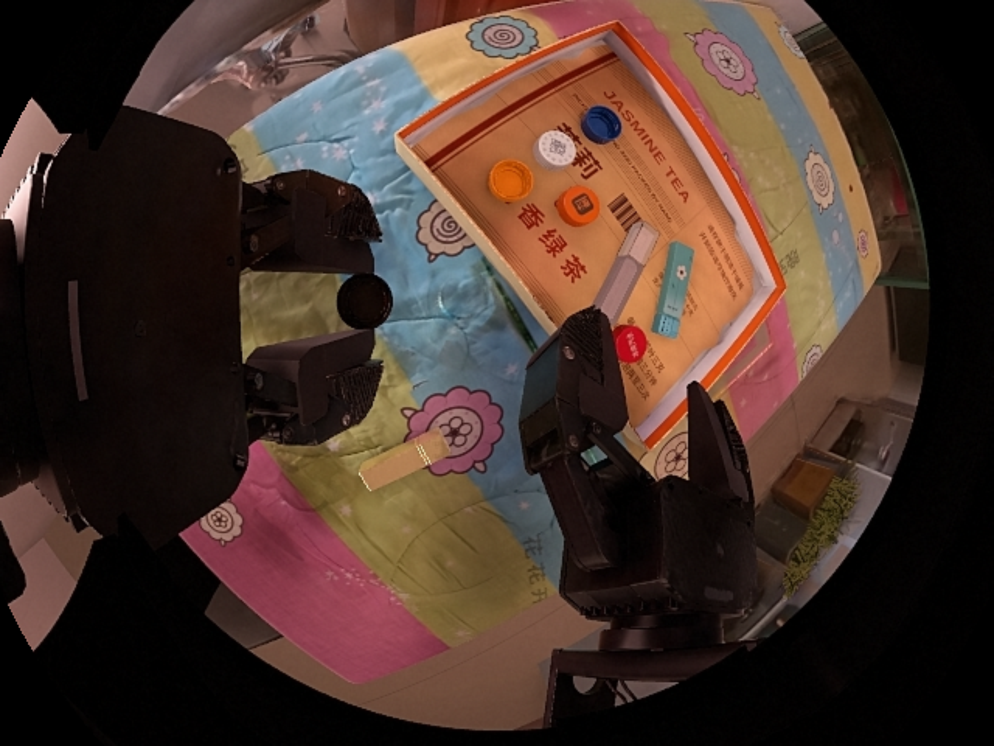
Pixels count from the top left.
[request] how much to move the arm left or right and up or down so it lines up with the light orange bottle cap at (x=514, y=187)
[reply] 7.4 centimeters right / 8.3 centimeters up
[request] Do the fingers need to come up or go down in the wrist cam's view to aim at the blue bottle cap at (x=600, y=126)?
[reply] Up
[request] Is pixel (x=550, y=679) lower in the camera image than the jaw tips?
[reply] Yes
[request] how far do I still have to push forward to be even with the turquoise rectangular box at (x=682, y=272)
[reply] 12.0 centimeters
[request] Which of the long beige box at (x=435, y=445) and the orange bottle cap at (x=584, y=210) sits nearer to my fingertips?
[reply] The long beige box
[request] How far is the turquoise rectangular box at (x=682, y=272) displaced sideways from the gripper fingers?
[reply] 21.4 centimeters right
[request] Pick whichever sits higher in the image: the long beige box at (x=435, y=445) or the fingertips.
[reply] The fingertips
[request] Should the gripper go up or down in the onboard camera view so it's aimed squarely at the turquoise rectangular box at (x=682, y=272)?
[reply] Up
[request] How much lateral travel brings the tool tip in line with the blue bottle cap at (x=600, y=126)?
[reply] 14.3 centimeters right
